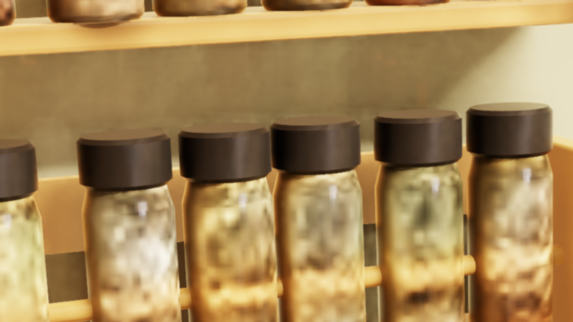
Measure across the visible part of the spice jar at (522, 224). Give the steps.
Actual size ~ 4.0 cm
Endpoints: (467, 224), (553, 224)
Size in pixels = 553 - 467 = 86 px
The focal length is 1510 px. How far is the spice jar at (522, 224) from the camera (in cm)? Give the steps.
Depth = focal length * actual size / size in pixels = 1510 * 4.0 / 86 = 70.2 cm
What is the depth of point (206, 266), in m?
0.669
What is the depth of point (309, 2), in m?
0.649
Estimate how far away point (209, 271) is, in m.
0.669
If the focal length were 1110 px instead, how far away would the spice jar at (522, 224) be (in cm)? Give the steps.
Depth = focal length * actual size / size in pixels = 1110 * 4.0 / 86 = 51.6 cm
